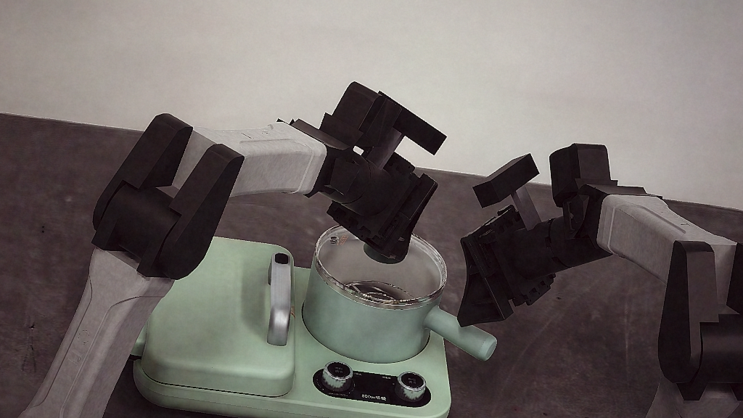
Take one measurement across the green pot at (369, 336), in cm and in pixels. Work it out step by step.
Actual size: about 22.8 cm
Edges: (304, 299), (496, 340)
Size in the image = sqrt((496 - 304)^2 + (340 - 299)^2) = 196 px
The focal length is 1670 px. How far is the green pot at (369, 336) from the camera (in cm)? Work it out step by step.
Depth = focal length * actual size / size in the image = 1670 * 22.8 / 196 = 194.3 cm
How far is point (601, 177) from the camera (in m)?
1.759
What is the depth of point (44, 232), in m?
2.097
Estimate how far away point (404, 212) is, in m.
1.844
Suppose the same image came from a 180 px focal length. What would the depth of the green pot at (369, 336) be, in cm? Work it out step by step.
Depth = focal length * actual size / size in the image = 180 * 22.8 / 196 = 20.9 cm
